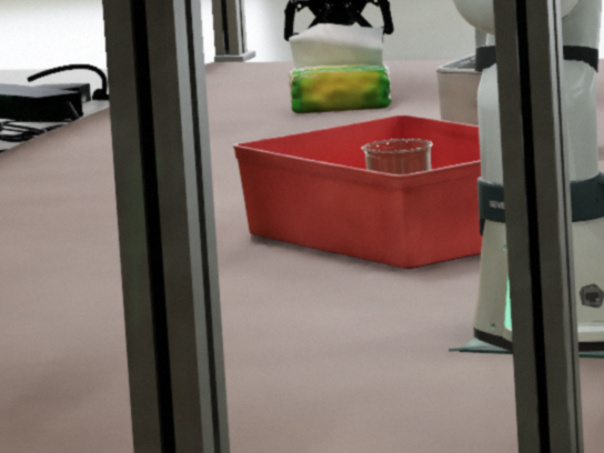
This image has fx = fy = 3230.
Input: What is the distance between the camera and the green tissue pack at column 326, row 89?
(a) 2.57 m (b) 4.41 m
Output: (b)
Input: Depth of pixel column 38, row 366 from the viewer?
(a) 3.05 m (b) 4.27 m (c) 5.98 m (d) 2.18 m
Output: (a)
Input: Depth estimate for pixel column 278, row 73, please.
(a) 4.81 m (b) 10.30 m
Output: (a)
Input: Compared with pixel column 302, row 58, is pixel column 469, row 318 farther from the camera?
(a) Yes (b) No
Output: (b)
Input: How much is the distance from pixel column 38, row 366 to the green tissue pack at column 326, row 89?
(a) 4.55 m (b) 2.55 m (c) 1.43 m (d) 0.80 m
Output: (c)
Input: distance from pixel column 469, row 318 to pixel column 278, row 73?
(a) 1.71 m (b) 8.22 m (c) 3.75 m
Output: (a)
